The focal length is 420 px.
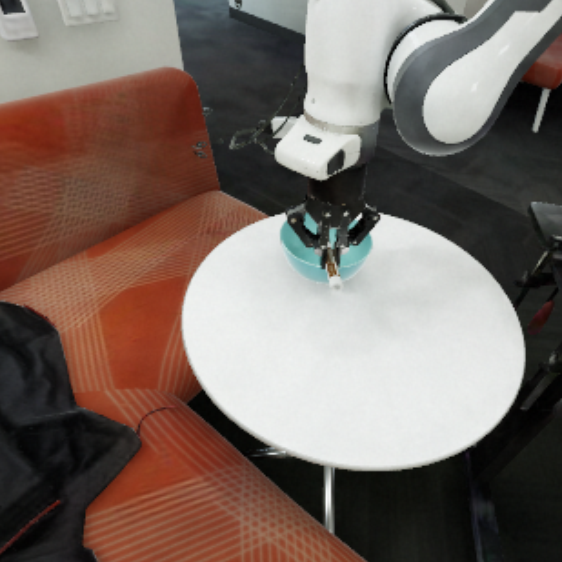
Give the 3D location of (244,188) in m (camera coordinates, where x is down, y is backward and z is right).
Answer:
(-0.450, -2.327, -0.129)

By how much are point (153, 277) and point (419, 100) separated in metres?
0.919

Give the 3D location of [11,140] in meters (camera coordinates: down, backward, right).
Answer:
(-0.274, -1.047, -0.532)

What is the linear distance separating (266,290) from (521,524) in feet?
3.434

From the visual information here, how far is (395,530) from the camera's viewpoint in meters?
1.050

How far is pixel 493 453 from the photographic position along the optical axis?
0.966m

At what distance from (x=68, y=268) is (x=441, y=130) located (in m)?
1.045

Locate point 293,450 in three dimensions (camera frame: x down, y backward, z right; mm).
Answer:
(232, -537, 27)

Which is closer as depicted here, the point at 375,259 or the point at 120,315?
the point at 375,259

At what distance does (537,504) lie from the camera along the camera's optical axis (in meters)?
1.070

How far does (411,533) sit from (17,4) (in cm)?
166.5

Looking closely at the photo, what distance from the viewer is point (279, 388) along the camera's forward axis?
0.609 metres

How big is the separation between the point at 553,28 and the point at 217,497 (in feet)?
2.646

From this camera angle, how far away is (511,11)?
0.329 m

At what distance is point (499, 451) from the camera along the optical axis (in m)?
0.939

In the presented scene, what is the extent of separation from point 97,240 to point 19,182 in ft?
0.730

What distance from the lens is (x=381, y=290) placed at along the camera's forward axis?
0.764m

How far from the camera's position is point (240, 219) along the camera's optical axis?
137.7 centimetres

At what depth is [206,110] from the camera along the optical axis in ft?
1.447
